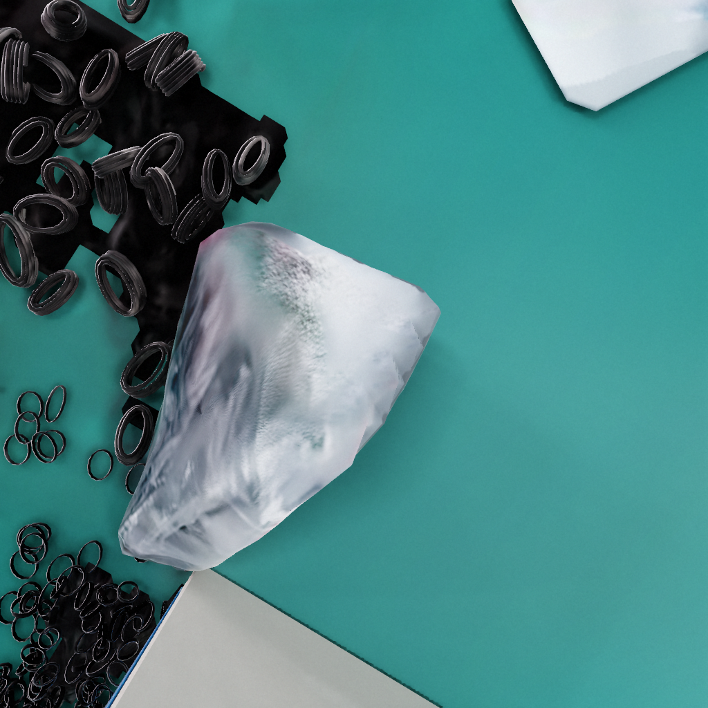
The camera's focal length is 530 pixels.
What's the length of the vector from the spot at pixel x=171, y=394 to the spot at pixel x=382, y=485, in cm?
21.9cm
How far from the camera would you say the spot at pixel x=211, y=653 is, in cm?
38.2cm
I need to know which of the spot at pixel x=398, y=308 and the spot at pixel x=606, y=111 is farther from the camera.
The spot at pixel x=606, y=111
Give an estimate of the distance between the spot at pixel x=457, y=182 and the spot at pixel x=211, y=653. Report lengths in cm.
46.1cm
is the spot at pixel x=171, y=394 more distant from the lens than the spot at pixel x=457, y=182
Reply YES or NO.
NO
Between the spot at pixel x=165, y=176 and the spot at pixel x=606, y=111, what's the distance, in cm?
43.9cm
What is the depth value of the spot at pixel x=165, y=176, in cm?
45.9cm
